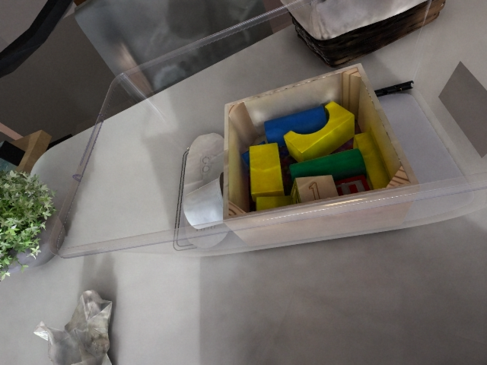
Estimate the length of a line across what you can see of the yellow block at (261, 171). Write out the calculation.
Physical span ≈ 2.9 cm
Endpoints: (250, 173), (280, 169)
Apparent span = sqrt((280 - 250)^2 + (173 - 169)^2) = 30 px
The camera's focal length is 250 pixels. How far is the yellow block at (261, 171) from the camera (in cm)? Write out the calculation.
Depth = focal length * physical span / apparent span = 250 * 2.9 / 30 = 24.2 cm
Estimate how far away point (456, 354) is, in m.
0.16
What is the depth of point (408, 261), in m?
0.19
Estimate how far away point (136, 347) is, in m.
0.23
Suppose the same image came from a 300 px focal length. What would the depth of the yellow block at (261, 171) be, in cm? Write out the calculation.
Depth = focal length * physical span / apparent span = 300 * 2.9 / 30 = 29.0 cm
